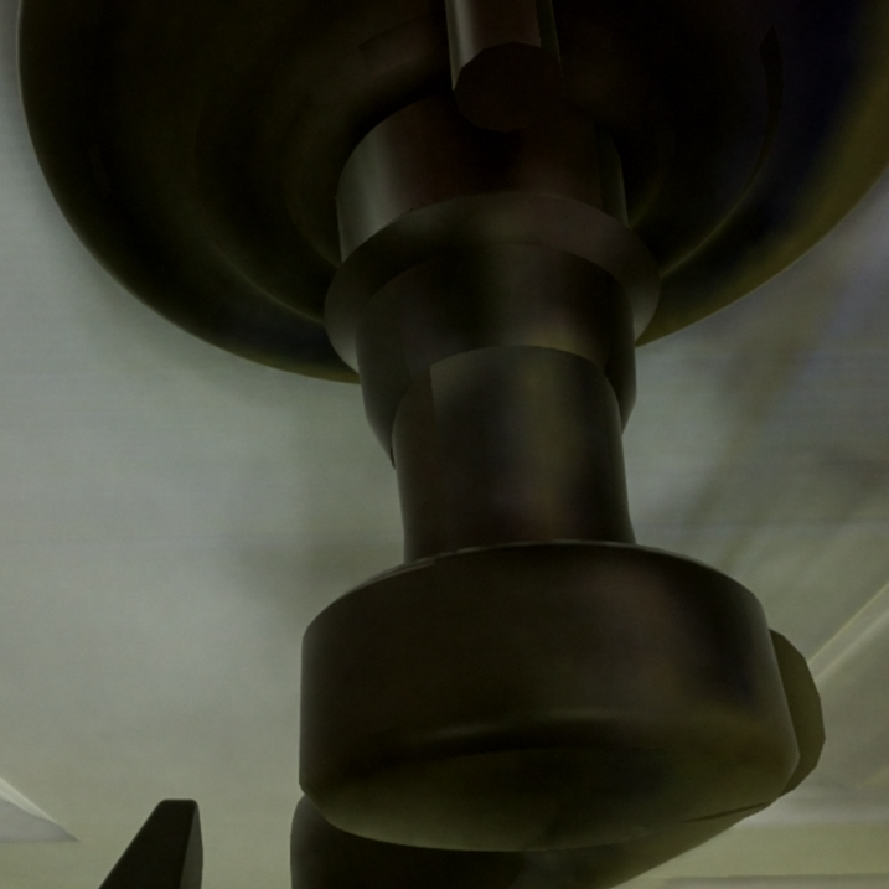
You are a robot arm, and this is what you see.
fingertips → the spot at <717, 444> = 6.5 centimetres
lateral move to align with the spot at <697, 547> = 5.3 centimetres to the right
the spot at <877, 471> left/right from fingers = 7.0 centimetres to the right
